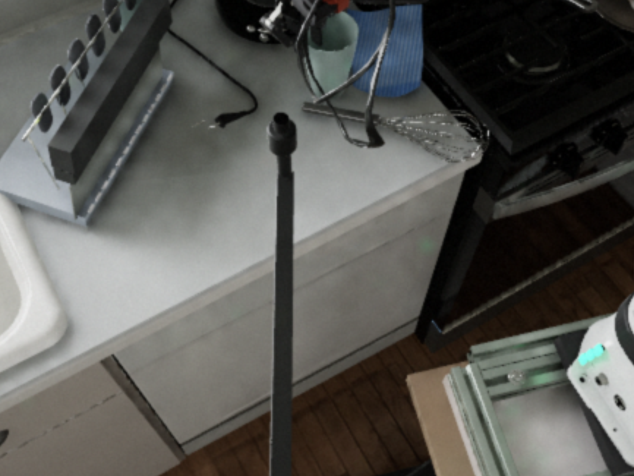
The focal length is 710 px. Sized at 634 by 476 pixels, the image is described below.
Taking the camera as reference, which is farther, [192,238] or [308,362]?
[308,362]

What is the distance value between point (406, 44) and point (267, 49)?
239 millimetres

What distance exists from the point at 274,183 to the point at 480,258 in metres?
0.532

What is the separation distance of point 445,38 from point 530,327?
96.5 cm

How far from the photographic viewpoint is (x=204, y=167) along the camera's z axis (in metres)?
1.113

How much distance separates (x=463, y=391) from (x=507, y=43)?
613mm

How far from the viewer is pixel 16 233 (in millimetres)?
1031

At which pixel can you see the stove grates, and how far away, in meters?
[574,114], 1.125 meters

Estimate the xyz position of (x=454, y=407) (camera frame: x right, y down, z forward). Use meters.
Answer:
(0.207, 0.256, 1.063)

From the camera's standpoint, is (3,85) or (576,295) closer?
(3,85)

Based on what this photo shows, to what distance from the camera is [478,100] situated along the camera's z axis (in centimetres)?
113.5

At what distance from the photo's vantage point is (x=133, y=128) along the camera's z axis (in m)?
1.117

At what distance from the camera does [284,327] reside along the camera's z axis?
69.0 cm

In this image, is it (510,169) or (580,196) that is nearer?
(510,169)

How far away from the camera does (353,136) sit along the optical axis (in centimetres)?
114.2

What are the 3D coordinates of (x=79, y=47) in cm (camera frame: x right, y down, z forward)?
(-33.9, -27.1, 101.4)

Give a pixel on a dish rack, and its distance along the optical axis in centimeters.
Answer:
(84, 110), 98.9 centimeters

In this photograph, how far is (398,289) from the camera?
58.38 inches

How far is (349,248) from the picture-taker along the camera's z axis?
119.0cm
